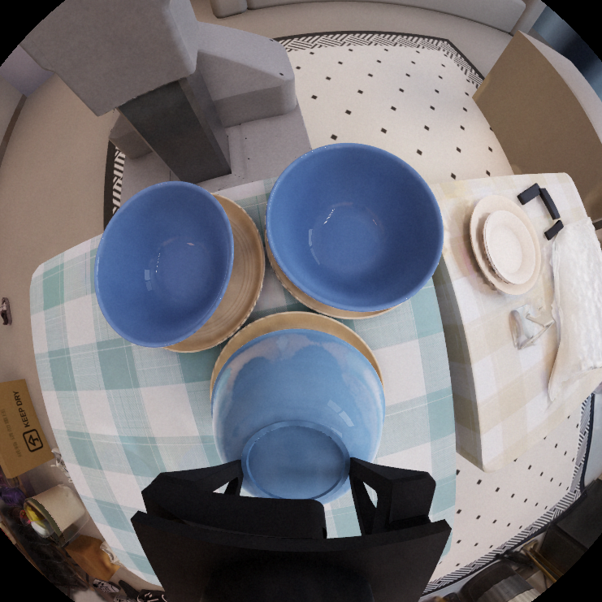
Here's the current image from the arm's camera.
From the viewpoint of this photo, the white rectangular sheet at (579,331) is 0.31 m away.
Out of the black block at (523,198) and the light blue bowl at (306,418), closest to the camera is the light blue bowl.
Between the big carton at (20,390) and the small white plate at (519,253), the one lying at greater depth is the big carton.
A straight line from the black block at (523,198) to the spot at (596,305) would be 0.28 m long.
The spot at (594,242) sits 0.31 m from the camera.
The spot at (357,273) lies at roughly 0.30 m from the camera.
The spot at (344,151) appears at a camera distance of 0.24 m.
